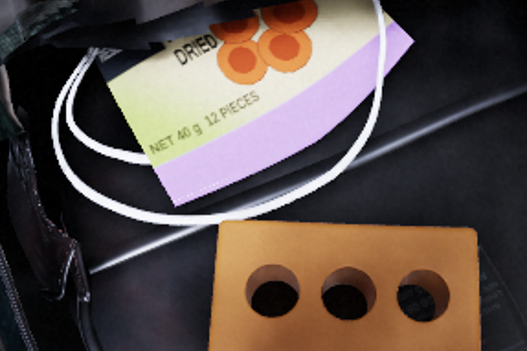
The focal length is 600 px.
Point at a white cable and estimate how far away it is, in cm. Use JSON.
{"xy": [107, 151], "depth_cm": 26.1}
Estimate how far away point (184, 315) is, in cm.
23.4
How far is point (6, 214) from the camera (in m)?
0.300
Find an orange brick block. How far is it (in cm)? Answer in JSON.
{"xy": [368, 269], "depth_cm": 21.7}
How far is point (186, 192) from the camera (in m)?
0.251
